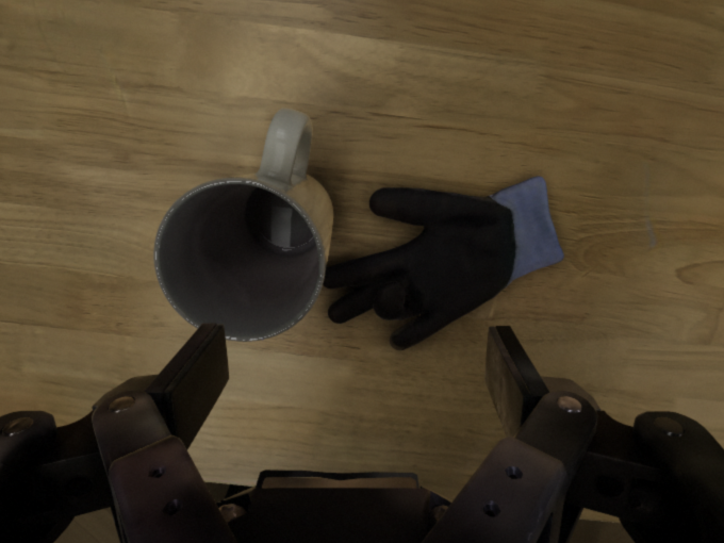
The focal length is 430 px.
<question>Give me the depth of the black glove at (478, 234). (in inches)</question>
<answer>The depth is 12.5 inches.</answer>
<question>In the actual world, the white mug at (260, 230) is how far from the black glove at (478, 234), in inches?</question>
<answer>Roughly 6.5 inches.</answer>
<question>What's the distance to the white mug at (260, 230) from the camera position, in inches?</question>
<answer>Roughly 13.0 inches from the viewpoint.</answer>
